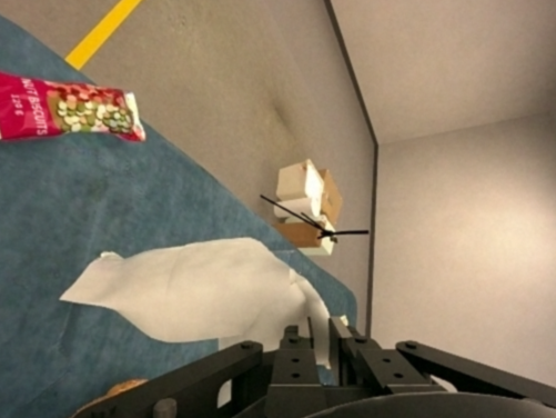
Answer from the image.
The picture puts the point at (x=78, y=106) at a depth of 0.321m.
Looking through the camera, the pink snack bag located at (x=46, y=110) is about 0.300m away.
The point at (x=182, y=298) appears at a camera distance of 0.142m.
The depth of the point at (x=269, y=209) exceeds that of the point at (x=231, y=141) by 0.291m.
